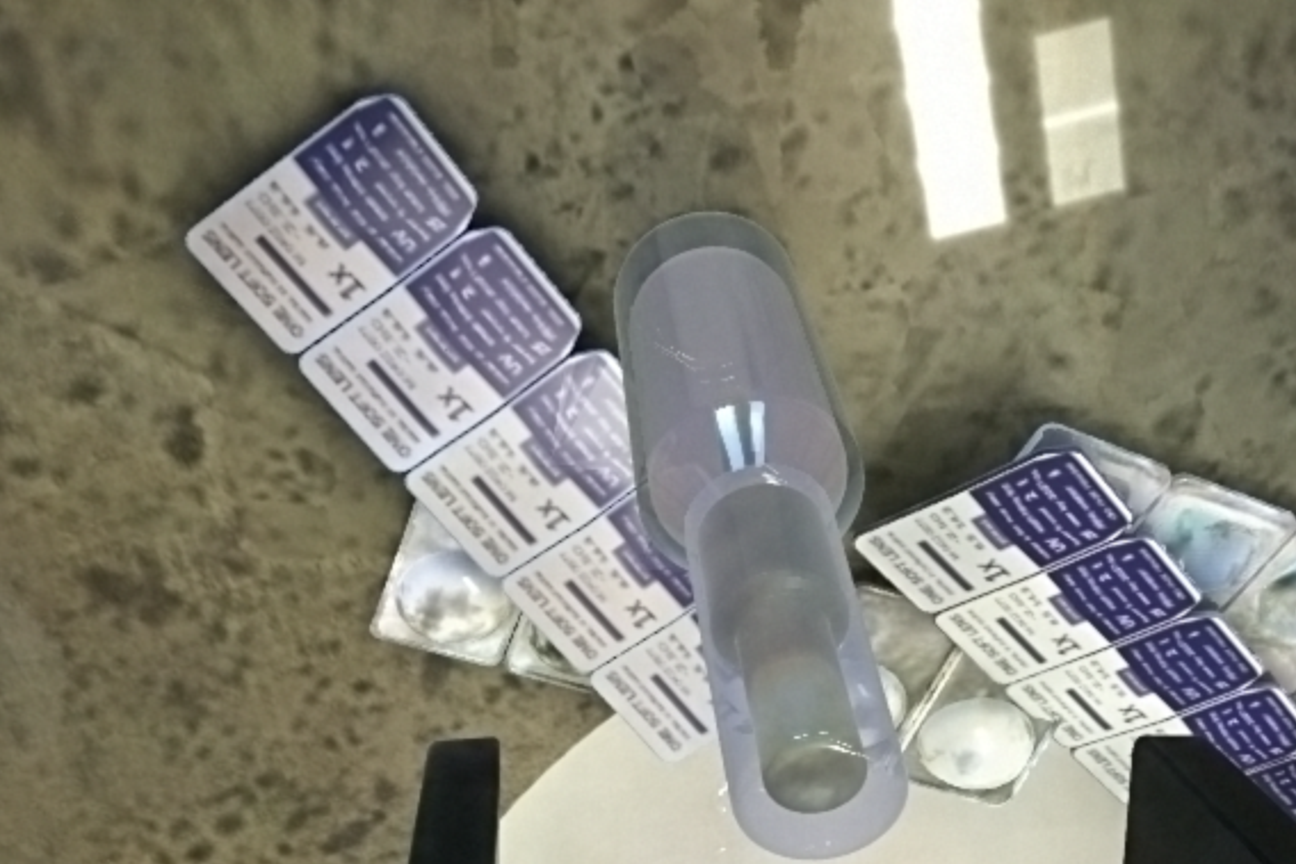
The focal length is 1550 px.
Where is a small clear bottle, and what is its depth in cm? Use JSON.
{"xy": [733, 324], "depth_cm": 23.6}
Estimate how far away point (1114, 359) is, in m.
0.29
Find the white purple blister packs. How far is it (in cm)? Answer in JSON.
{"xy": [1114, 669], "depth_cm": 31.8}
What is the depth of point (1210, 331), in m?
0.29
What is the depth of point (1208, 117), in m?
0.27
